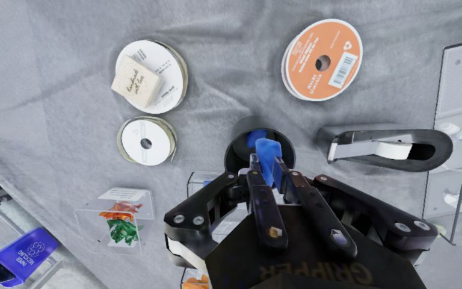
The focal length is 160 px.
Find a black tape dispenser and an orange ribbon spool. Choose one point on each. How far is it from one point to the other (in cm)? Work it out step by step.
Black tape dispenser: pixel (426, 147), depth ≈ 23.0 cm
Orange ribbon spool: pixel (341, 40), depth ≈ 21.0 cm
Gap in the image plane ≈ 19.3 cm
Depth gap = 23.0 - 21.0 = 2.0 cm
Straight-line distance = sqrt(gap in the image plane^2 + depth gap^2) = sqrt(19.3^2 + 2.0^2) = 19.4 cm
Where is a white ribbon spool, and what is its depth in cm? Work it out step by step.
Pixel: (157, 139)
Opposite edges: (146, 116), (146, 164)
Size in the image = 164 - 116 = 48 px
Actual size ≈ 8.5 cm
Distance from the camera = focal length * actual size / size in the image = 160 * 8.5 / 48 = 28.3 cm
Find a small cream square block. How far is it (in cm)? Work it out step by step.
Pixel: (135, 83)
Opposite edges: (126, 98), (146, 65)
Size in the image = sqrt((146 - 126)^2 + (98 - 65)^2) = 39 px
Actual size ≈ 5.2 cm
Distance from the camera = focal length * actual size / size in the image = 160 * 5.2 / 39 = 21.3 cm
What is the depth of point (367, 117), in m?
0.270
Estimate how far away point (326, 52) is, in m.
0.216
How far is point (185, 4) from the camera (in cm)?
22.5
